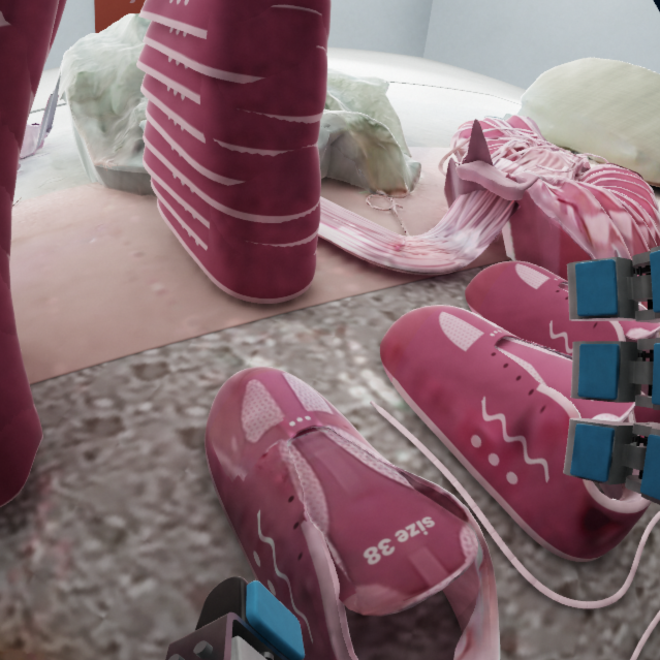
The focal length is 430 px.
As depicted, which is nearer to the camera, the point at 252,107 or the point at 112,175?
the point at 252,107

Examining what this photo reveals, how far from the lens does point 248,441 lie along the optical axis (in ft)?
0.800

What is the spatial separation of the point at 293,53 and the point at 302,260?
0.673 ft

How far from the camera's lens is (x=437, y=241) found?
1.802ft

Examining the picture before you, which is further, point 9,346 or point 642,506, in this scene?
point 642,506

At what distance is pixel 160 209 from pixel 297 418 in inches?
15.73

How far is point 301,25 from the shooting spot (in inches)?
11.07

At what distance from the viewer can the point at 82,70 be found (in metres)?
0.592

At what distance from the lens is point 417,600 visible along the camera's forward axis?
0.466 feet

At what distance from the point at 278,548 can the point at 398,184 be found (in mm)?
635

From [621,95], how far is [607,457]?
5.711 ft

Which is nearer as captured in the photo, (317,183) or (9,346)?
(9,346)

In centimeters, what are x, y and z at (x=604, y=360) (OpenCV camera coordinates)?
(10.9, 1.1, 14.7)

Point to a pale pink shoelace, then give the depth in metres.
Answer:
(618, 595), 0.232 metres

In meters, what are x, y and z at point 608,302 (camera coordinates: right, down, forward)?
(0.109, -0.012, 0.145)

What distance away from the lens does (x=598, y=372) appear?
0.489ft

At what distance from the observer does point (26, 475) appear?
214 mm

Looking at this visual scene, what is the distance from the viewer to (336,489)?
0.198 m

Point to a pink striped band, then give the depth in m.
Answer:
(359, 238), 0.535 m
